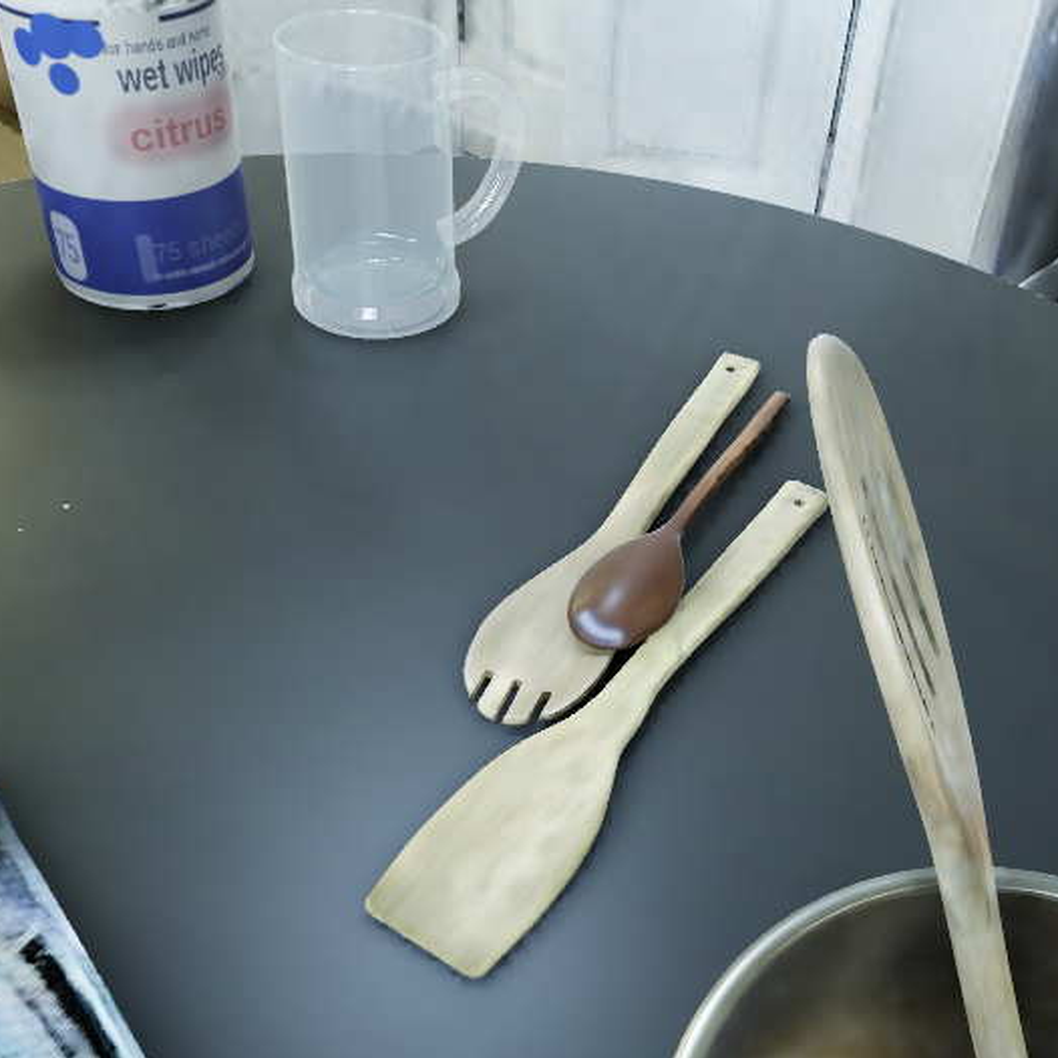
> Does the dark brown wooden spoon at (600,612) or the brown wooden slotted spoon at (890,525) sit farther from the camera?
The dark brown wooden spoon is further away.
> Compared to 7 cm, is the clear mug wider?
Yep.
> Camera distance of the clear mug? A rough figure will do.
Close to 65 cm.
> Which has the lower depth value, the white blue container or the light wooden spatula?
Looks like the light wooden spatula.
